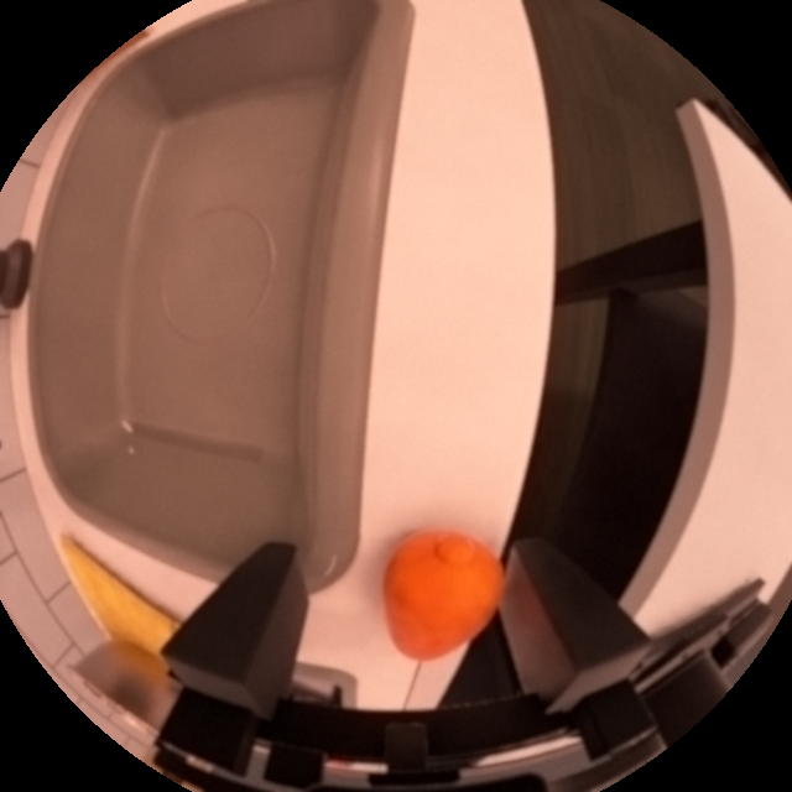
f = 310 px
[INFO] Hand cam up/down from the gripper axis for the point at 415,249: up
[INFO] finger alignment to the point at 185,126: left 5 inches, then up 8 inches
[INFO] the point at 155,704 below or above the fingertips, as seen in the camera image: below
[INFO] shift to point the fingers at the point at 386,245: left 0 inches, then up 3 inches
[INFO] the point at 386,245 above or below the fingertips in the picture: above
